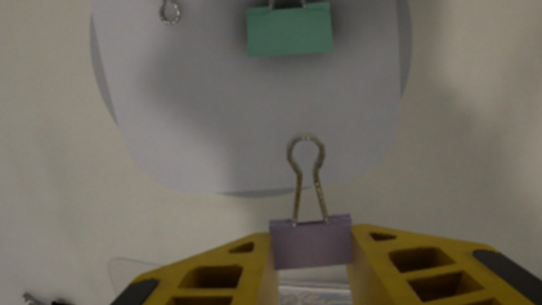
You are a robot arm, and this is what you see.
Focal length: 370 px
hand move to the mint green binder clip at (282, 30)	Left 0.3 inches; up 1.8 inches; forward 2.1 inches.
